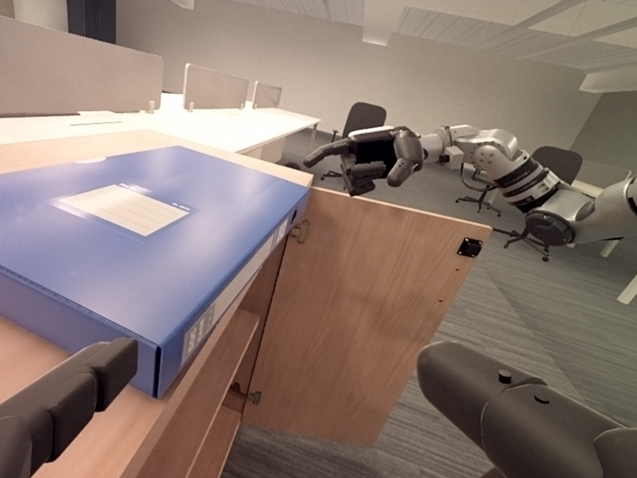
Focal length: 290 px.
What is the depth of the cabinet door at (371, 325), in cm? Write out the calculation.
True size ~ 44.5 cm
Opposite edges: (271, 300), (430, 341)
Size in pixels = sqrt((430 - 271)**2 + (341 - 300)**2) = 164 px
Distance from the camera = focal length * true size / size in pixels = 290 * 44.5 / 164 = 78.7 cm
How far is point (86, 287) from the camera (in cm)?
15.5
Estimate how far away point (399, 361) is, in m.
0.82
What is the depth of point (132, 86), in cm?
150.1
